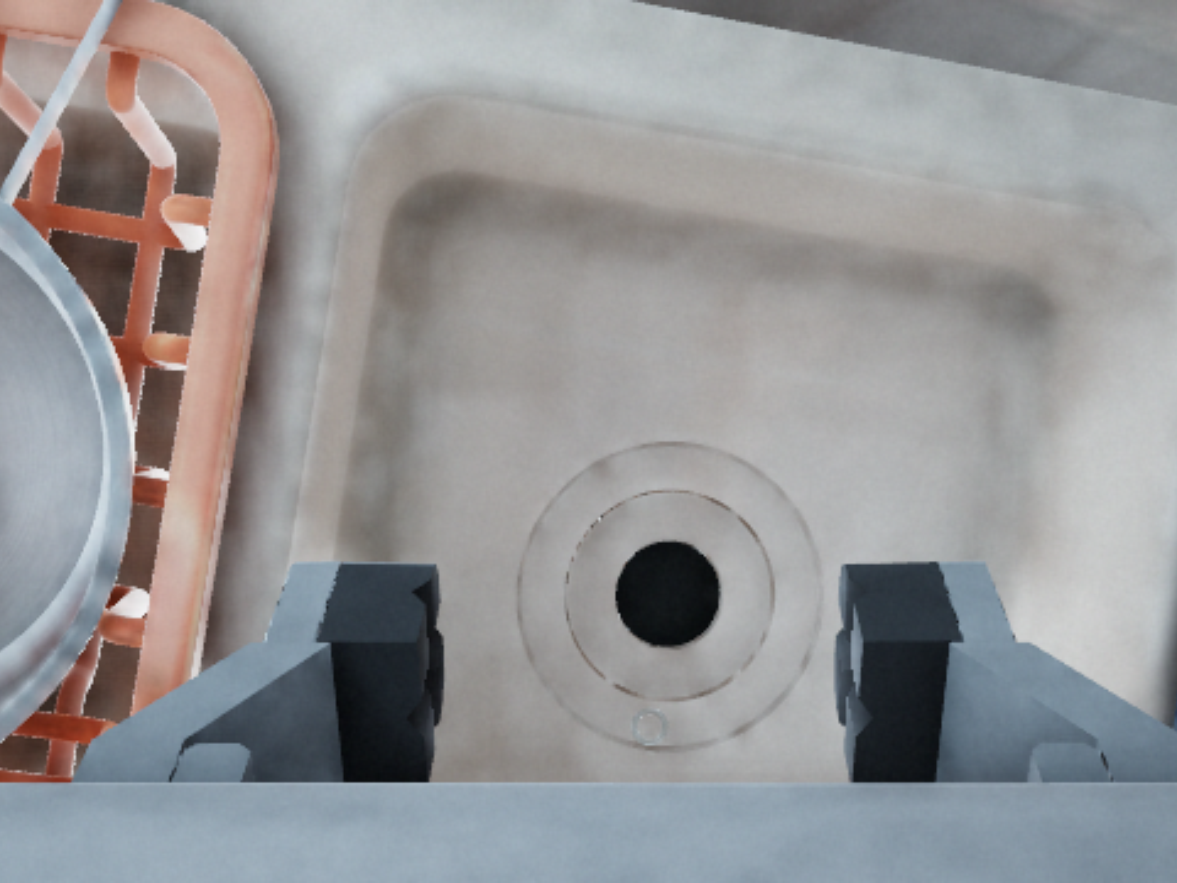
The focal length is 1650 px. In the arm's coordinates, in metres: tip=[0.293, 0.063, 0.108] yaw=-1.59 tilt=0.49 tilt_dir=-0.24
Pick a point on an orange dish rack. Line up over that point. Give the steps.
Orange dish rack: at (202, 55)
Where the gripper would land: (558, 544)
Gap right in the picture ≈ -0.053 m
Gap up in the picture ≈ 0.072 m
Picture right, in the arm's axes = (cos(yaw), sin(yaw)) = (cos(-1.59), sin(-1.59)) = (-0.019, -1.000)
Picture up, in the arm's axes = (-sin(yaw), cos(yaw)) = (1.000, -0.019)
Move = gap right × picture right + gap up × picture up = -0.053 × (-0.019, -1.000) + 0.072 × (1.000, -0.019) = (0.073, 0.052) m
Goal = tip + move = (0.293, 0.063) + (0.073, 0.052) = (0.366, 0.115) m
Length of the move = √(0.073² + 0.052²) = 0.090 m
Lined up before the move (within 0.02 m)? 0.090 ≥ 0.02, so no
